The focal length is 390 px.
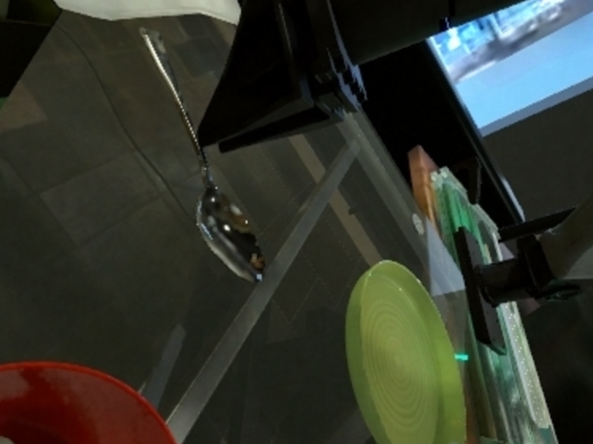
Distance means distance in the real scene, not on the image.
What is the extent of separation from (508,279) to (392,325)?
29.6 centimetres

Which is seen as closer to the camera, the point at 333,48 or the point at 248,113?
the point at 333,48

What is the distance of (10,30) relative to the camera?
0.082 metres

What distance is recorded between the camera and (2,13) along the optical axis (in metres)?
0.084

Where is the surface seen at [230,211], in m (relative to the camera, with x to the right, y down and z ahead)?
(-0.046, -0.008, 0.264)

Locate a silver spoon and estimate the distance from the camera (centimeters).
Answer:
(230, 246), 25.1 centimeters

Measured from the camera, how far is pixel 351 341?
1.020 feet

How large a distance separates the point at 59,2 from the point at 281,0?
0.444 feet

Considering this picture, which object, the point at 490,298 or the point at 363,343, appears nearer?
the point at 363,343

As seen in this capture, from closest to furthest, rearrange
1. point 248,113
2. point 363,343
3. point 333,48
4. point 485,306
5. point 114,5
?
point 333,48
point 248,113
point 114,5
point 363,343
point 485,306

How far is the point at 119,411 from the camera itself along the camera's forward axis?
0.462 ft

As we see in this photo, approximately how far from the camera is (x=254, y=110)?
0.726ft

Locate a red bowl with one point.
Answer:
(15, 395)

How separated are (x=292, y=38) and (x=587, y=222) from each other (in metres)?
0.417

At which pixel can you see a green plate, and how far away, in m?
(405,400), 0.361 m

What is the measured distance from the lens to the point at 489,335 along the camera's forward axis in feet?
1.866

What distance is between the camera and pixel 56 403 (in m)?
0.139

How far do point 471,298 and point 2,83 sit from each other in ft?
2.082

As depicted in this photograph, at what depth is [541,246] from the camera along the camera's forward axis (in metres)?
0.558

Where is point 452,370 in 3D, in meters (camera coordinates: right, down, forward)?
(0.164, 0.155, 0.426)
